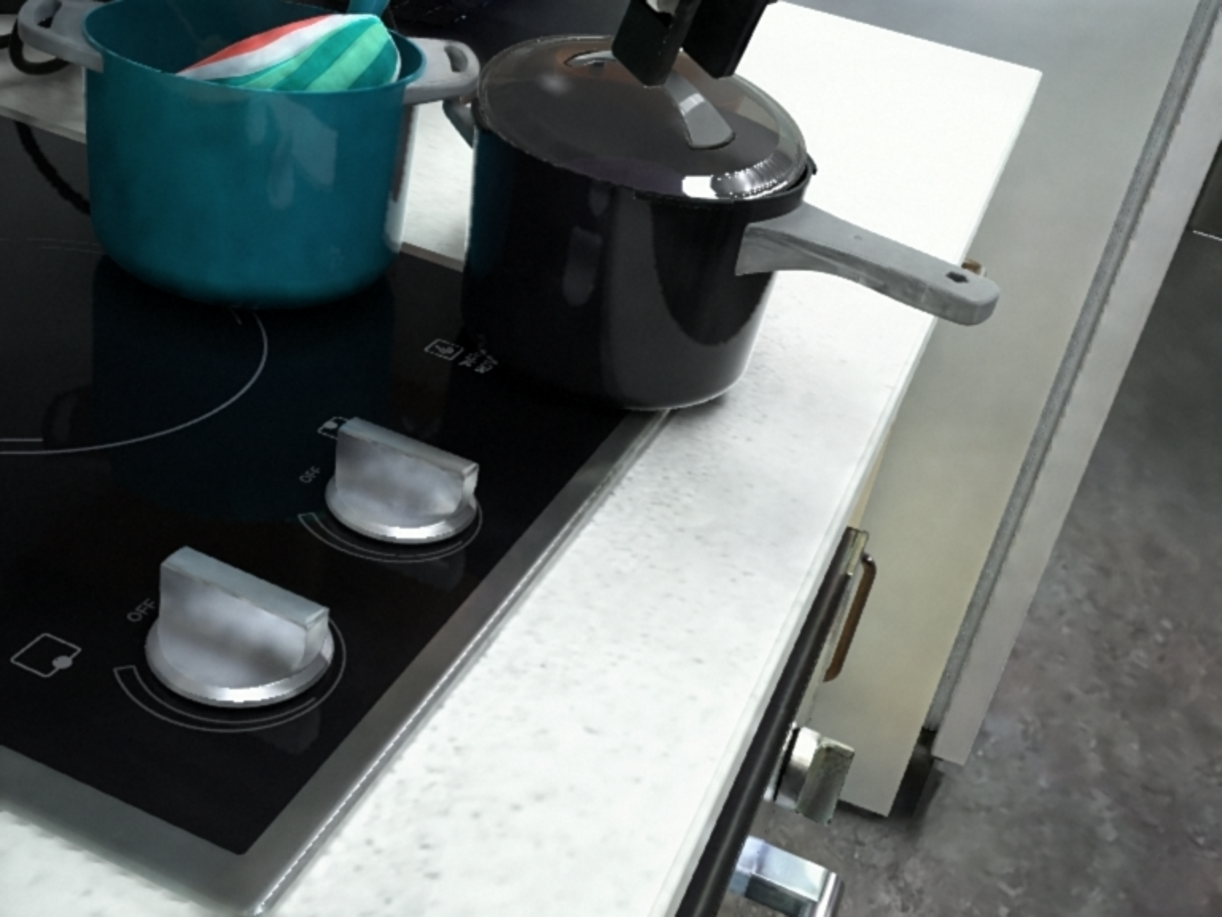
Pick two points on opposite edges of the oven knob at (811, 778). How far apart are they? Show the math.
Physical size: about 3.7 cm
Edge pixels: (799, 813), (827, 737)
Size in the image = sqrt((827 - 799)^2 + (813 - 737)^2) = 81 px
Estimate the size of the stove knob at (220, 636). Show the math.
Physical size: about 4.0 cm
Edge pixels: (159, 610), (319, 679)
Size in the image = sqrt((319 - 159)^2 + (679 - 610)^2) = 174 px
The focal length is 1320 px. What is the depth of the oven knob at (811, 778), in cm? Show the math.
Distance from the camera = focal length * physical size / size in the image = 1320 * 3.7 / 81 = 60.3 cm
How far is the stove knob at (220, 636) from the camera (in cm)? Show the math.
Distance from the camera = focal length * physical size / size in the image = 1320 * 4.0 / 174 = 30.3 cm
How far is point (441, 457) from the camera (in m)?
0.359
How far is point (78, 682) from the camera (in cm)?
29.1
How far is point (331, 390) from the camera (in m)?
0.418
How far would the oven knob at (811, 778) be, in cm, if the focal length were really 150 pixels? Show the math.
Distance from the camera = focal length * physical size / size in the image = 150 * 3.7 / 81 = 6.9 cm
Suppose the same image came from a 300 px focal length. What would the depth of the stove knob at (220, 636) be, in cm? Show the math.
Distance from the camera = focal length * physical size / size in the image = 300 * 4.0 / 174 = 6.9 cm
